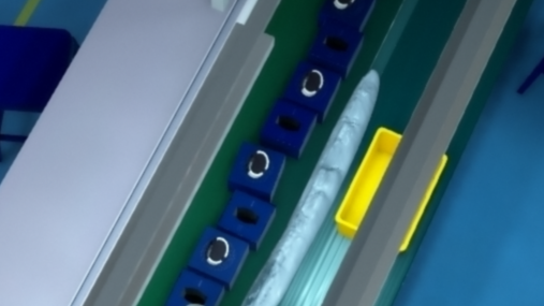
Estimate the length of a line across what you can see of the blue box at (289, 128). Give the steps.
True size ~ 13.1 cm
Edge pixels: (266, 119), (309, 137)
Size in the image = sqrt((309 - 266)**2 + (137 - 119)**2) = 47 px
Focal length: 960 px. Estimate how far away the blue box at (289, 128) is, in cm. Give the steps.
Depth = focal length * true size / size in the image = 960 * 13.1 / 47 = 267.6 cm
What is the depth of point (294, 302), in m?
2.59
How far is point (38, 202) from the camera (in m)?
2.74
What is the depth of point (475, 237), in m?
3.41
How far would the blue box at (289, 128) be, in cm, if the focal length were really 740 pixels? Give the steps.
Depth = focal length * true size / size in the image = 740 * 13.1 / 47 = 206.3 cm
